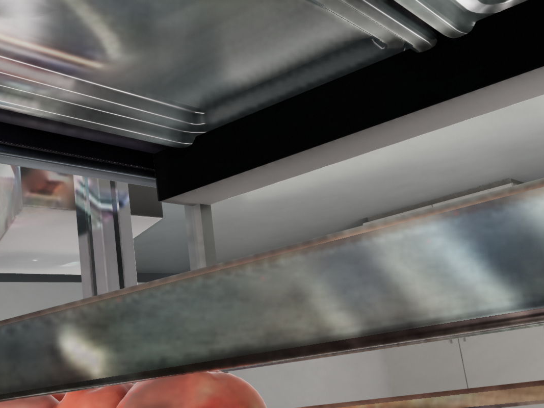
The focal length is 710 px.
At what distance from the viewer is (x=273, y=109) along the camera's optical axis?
1.461ft

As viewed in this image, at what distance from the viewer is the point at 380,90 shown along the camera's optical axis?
0.400m

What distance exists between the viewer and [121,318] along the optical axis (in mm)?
104

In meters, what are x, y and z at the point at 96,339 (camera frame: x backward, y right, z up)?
(-0.107, -0.027, -0.021)

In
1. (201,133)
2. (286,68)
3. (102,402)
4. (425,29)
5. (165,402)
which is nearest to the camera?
(165,402)

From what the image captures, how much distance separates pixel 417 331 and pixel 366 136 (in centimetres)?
35.0

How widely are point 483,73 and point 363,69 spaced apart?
2.84 inches

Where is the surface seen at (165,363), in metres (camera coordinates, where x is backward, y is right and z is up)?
(-0.098, -0.015, -0.022)

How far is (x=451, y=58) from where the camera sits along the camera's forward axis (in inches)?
14.79

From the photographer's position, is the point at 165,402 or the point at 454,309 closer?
the point at 454,309

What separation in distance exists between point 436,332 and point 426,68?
0.328 metres

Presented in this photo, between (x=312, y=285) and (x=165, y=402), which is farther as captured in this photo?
(x=165, y=402)

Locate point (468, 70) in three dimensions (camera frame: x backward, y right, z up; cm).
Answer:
(-36.9, 10.3, 7.0)

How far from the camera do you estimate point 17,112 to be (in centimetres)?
40.4

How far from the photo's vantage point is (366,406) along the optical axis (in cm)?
14.3

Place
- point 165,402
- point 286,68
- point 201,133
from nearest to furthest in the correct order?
point 165,402 → point 286,68 → point 201,133

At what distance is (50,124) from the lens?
428mm

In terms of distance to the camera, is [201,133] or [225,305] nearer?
[225,305]

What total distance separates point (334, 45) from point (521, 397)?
0.298 meters

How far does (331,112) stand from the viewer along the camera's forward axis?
16.49 inches

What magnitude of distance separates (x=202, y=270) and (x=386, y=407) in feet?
0.206

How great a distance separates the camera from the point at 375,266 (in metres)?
0.080
